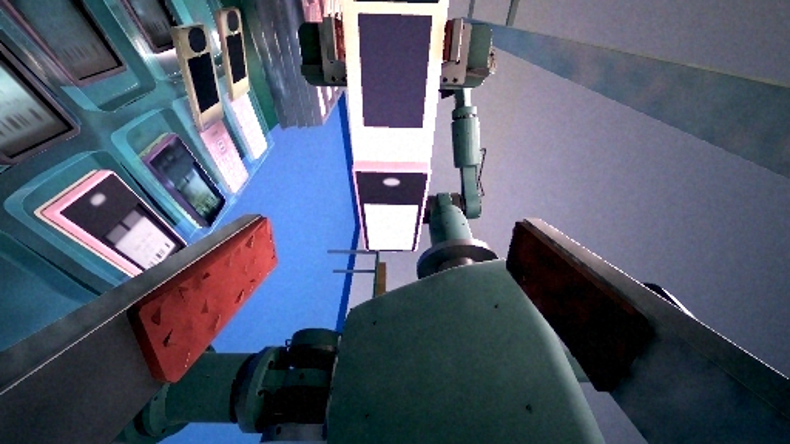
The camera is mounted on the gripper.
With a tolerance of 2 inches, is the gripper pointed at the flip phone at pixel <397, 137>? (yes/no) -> Yes
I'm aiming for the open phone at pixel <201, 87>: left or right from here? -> Left
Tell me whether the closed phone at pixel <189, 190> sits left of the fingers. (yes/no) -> Yes
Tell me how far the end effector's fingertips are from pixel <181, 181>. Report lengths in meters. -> About 0.321 meters
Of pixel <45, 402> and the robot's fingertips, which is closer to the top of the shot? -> The robot's fingertips
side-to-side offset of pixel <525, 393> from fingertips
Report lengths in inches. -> Right: 5.6 inches
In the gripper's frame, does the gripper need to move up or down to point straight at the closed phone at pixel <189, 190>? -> Down
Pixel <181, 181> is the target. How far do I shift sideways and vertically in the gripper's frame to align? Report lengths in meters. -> Left: 0.246 meters; down: 0.027 meters
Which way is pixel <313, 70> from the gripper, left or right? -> Left
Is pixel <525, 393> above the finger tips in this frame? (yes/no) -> No
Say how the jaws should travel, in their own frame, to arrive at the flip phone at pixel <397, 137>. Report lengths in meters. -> Right: 0.001 meters; up: 0.026 meters; forward: 0.098 meters
